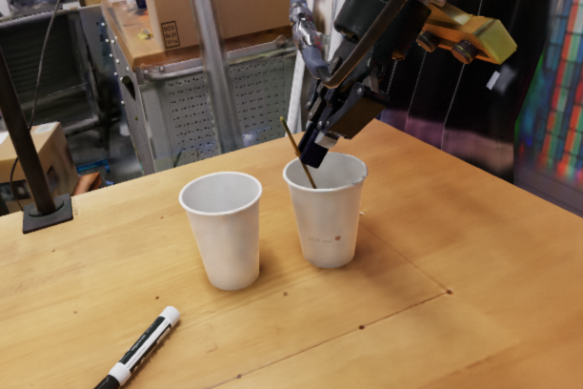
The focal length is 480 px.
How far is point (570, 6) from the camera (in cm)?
73.4
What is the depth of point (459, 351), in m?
0.417
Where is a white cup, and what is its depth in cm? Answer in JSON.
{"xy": [223, 229], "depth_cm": 47.8}
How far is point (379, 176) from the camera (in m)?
0.700
